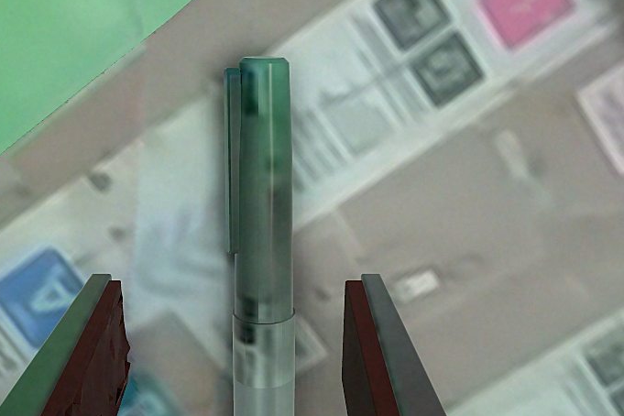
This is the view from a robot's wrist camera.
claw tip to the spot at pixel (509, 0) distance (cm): 9.2
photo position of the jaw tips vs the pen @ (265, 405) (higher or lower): higher
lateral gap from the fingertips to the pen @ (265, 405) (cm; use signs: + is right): +0.5
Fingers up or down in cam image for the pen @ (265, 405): down
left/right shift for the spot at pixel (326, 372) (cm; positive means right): +2.0
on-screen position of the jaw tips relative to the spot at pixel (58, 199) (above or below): below
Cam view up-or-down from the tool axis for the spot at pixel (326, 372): down
